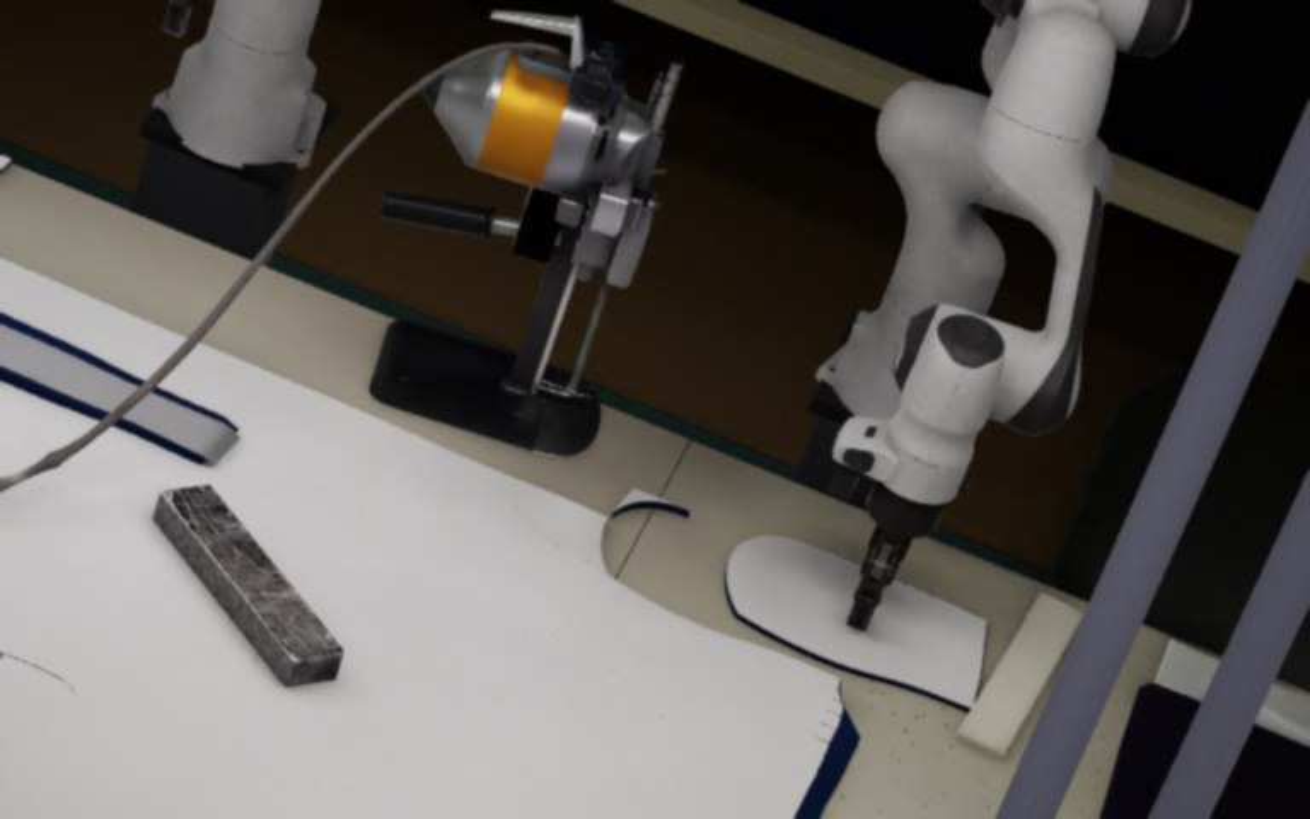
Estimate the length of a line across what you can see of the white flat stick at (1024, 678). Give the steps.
Physical size ≈ 5.0 cm
Opposite edges: (999, 663), (1041, 688)
Size in the image = sqrt((1041 - 999)^2 + (688 - 663)^2) = 49 px
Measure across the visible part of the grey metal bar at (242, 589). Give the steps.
Physical size ≈ 6.6 cm
Opposite edges: (221, 607), (274, 565)
Size in the image = sqrt((274 - 221)^2 + (607 - 565)^2) = 68 px
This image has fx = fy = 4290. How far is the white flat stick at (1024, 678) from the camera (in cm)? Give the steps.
Depth = focal length * physical size / size in the image = 4290 * 5.0 / 49 = 437.8 cm
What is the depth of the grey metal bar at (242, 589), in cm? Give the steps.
Depth = focal length * physical size / size in the image = 4290 * 6.6 / 68 = 416.4 cm
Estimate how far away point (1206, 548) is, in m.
5.49
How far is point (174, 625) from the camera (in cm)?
400.6
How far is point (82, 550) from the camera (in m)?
4.06
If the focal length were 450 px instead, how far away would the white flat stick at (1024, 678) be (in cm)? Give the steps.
Depth = focal length * physical size / size in the image = 450 * 5.0 / 49 = 45.9 cm
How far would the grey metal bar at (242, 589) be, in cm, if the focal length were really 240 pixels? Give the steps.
Depth = focal length * physical size / size in the image = 240 * 6.6 / 68 = 23.3 cm
